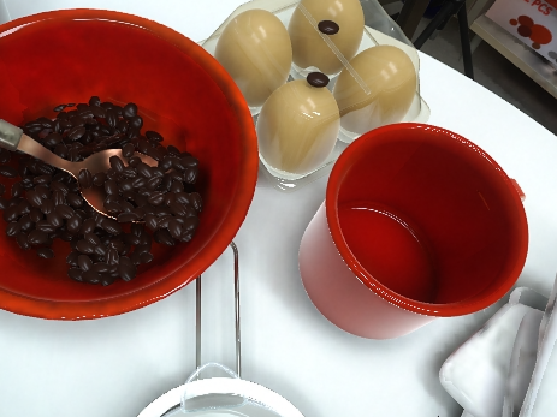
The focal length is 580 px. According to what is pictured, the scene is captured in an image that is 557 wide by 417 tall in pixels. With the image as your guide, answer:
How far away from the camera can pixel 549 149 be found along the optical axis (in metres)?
0.383

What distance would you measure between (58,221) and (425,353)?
0.668 feet

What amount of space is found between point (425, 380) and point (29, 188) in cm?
23.1

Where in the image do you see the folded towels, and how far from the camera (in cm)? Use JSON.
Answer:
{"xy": [489, 361], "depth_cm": 29.1}

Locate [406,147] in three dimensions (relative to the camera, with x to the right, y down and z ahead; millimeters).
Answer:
(61, -29, 280)

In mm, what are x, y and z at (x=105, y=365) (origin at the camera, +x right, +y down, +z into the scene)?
(-85, 78, 278)

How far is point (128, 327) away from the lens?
0.287 m

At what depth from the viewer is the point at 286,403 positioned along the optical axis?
0.862 ft

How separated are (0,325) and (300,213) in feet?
0.554

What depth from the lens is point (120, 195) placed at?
0.993ft

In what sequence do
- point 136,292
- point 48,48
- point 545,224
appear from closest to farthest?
1. point 136,292
2. point 48,48
3. point 545,224

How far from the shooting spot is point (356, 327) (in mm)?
290

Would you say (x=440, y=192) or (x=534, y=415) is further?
(x=440, y=192)

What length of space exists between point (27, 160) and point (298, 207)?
0.152m

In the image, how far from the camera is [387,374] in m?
0.304

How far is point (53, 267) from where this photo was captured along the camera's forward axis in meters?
0.284

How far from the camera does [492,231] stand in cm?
27.6

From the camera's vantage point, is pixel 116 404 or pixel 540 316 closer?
pixel 116 404

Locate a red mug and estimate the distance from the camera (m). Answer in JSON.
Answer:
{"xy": [386, 278], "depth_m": 0.324}
